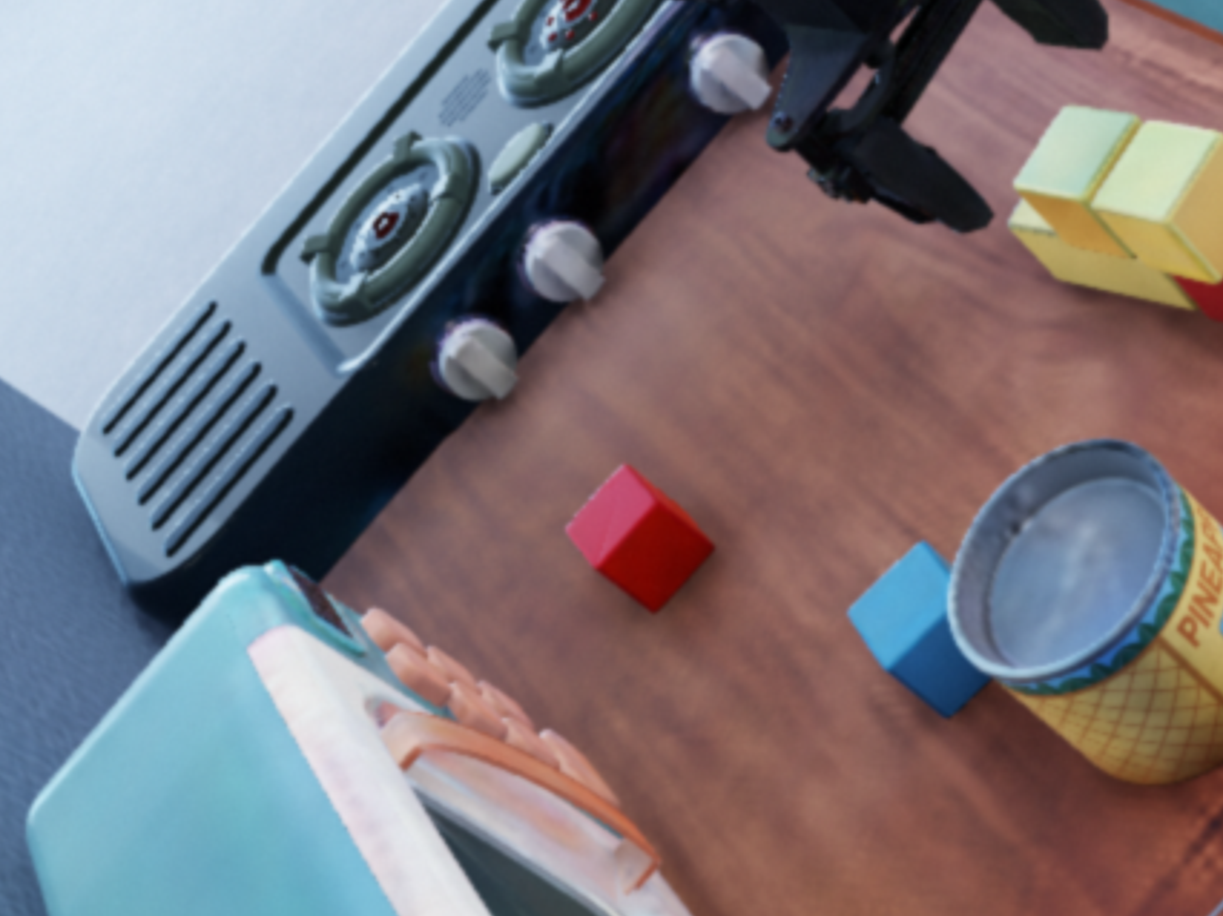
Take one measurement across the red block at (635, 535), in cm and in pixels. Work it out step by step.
Real size ≈ 4.1 cm
Opposite edges: (592, 497), (686, 582)
Size in the image = √((686 - 592)² + (582 - 497)²) = 127 px
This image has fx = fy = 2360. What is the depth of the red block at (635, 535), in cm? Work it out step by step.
Depth = focal length × real size / size in the image = 2360 × 4.1 / 127 = 76.2 cm
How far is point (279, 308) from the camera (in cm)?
93.9
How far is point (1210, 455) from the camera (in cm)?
62.8
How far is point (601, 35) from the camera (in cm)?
88.1
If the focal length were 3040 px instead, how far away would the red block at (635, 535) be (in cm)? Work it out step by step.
Depth = focal length × real size / size in the image = 3040 × 4.1 / 127 = 98.1 cm
